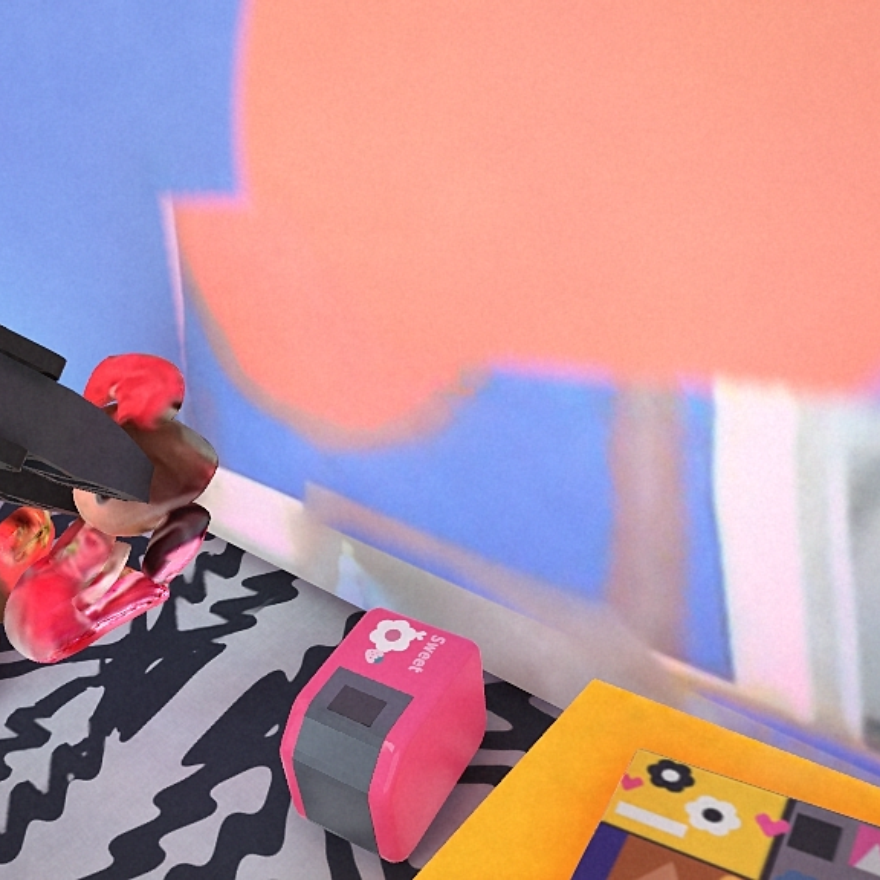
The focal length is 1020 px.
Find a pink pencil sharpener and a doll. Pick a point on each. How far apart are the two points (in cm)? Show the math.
Pink pencil sharpener: pixel (399, 676), depth ≈ 40.2 cm
Doll: pixel (71, 585), depth ≈ 37.8 cm
Gap across the image ≈ 12.8 cm
Depth gap = 40.2 - 37.8 = 2.4 cm
Straight-line distance = √(gap across the image² + depth gap²) = √(12.8² + 2.4²) = 13.0 cm
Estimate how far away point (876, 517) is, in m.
0.335
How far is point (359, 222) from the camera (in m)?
0.437
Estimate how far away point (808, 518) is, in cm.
35.0
